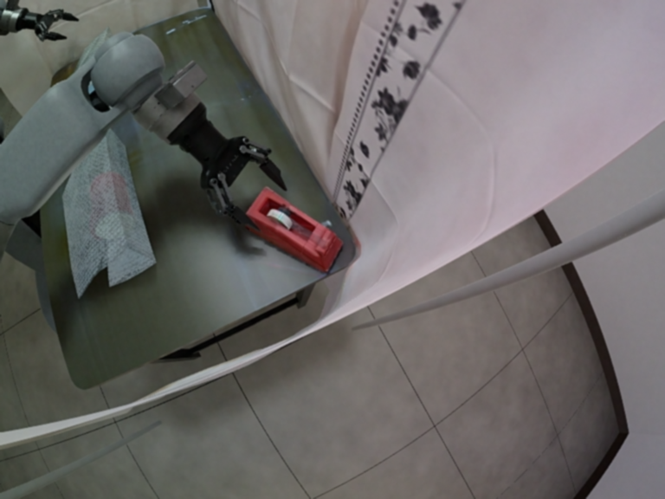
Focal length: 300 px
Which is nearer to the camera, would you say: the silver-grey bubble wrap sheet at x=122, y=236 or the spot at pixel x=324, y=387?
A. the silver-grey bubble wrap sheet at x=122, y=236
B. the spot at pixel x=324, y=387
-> A
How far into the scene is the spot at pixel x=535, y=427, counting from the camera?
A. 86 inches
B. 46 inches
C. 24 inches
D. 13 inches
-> B
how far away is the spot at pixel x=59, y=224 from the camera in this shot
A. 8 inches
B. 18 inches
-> B
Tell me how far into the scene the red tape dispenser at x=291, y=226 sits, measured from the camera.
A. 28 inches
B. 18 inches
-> B
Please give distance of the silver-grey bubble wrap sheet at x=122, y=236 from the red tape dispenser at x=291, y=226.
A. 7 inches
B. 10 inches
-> B
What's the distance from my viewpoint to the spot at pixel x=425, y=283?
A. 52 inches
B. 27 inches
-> A
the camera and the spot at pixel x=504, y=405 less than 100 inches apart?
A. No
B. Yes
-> B
